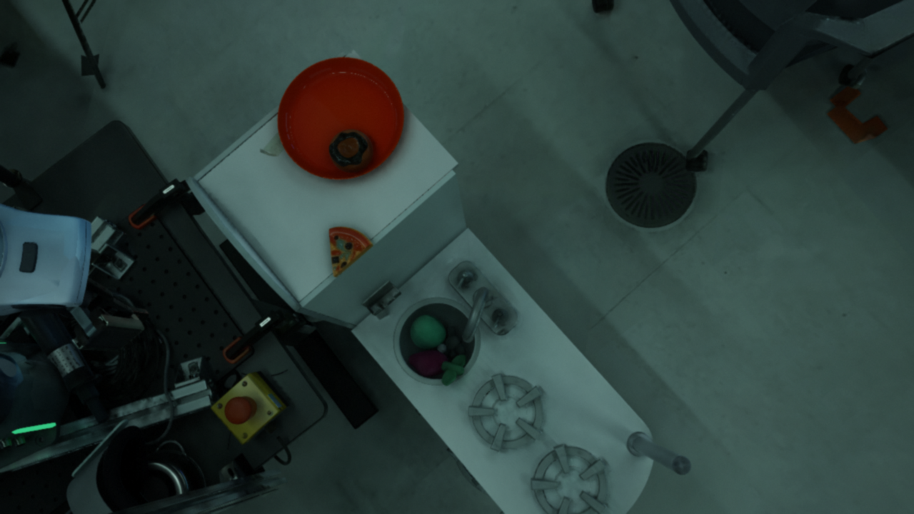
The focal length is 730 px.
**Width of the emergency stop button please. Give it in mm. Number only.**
89

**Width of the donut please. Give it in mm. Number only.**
62

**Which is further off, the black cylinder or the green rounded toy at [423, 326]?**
green rounded toy

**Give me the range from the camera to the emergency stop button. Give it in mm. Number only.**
1006

